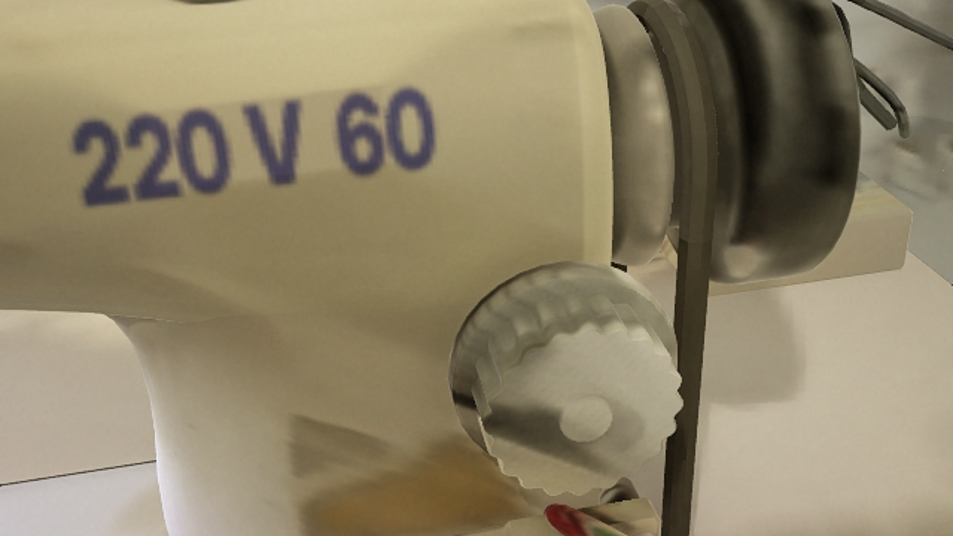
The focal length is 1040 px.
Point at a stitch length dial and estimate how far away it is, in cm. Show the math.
Pixel: (590, 395)
Edge pixels: (454, 408), (677, 349)
Apparent span = √((677 - 454)² + (408 - 349)²) = 231 px
Actual span ≈ 6.1 cm
Depth = focal length × actual span / apparent span = 1040 × 6.1 / 231 = 27.5 cm
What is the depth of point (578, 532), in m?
0.278
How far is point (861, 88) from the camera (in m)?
0.551
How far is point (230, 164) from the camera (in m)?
0.247
